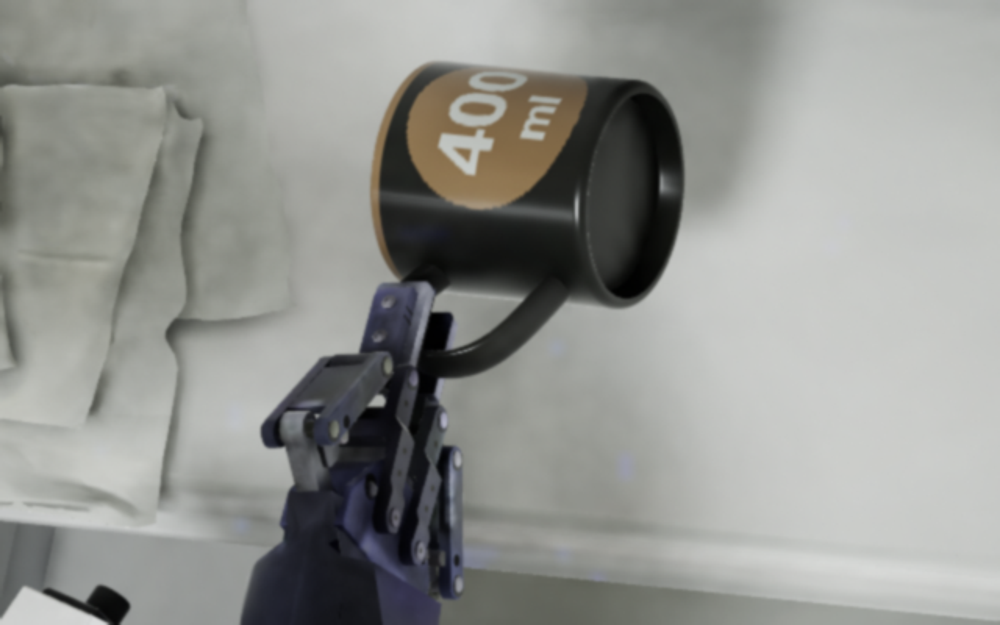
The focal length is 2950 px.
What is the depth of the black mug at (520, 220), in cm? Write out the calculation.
Real span: about 12.2 cm
Opposite edges: (371, 220), (680, 220)
Span in the image = 680 - 371 = 309 px
Distance = focal length * real span / span in the image = 2950 * 12.2 / 309 = 116.5 cm
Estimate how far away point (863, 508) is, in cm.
117.6
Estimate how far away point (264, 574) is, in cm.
104.0
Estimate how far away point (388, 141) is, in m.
1.116
